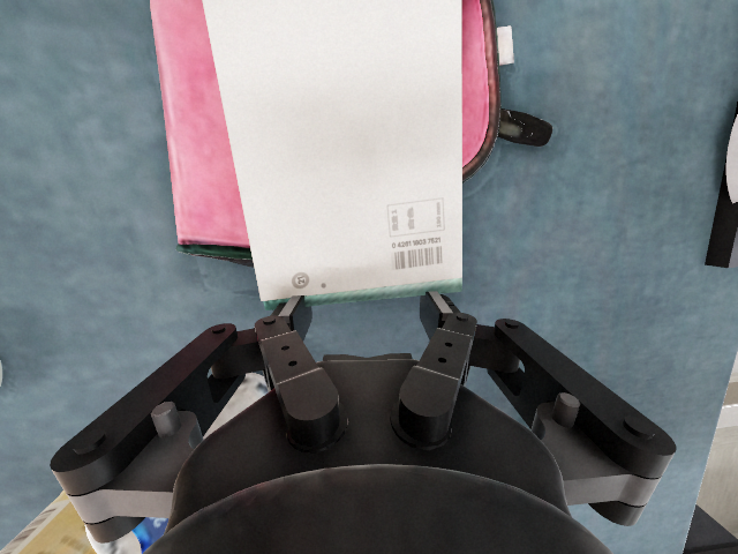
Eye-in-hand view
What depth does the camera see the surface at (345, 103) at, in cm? approximately 11.7cm
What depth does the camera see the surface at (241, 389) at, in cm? approximately 17.1cm
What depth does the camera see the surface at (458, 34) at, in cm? approximately 11.4cm
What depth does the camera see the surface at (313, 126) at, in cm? approximately 11.9cm
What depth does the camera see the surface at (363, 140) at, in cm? approximately 12.1cm
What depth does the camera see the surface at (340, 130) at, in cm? approximately 12.0cm
